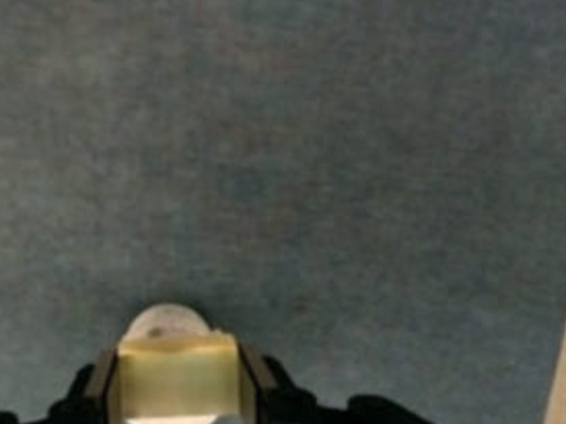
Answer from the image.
Between the spot at 208,52 and the small block near 180,379, the object deeper in the scene is the spot at 208,52.
Between the spot at 295,420 and the spot at 548,36, the one more in the foreground is the spot at 295,420.
Between the spot at 147,239 and the spot at 410,260, the lens is nearest to the spot at 147,239.
The photo places the spot at 317,311 at a depth of 9 in.
Measured in 3D, the distance from the spot at 317,311 to the small block near 180,379 is 5 in.
The spot at 482,320 is at a depth of 10 in.
The estimated distance from the spot at 410,260 to the spot at 147,239 is 6 in.
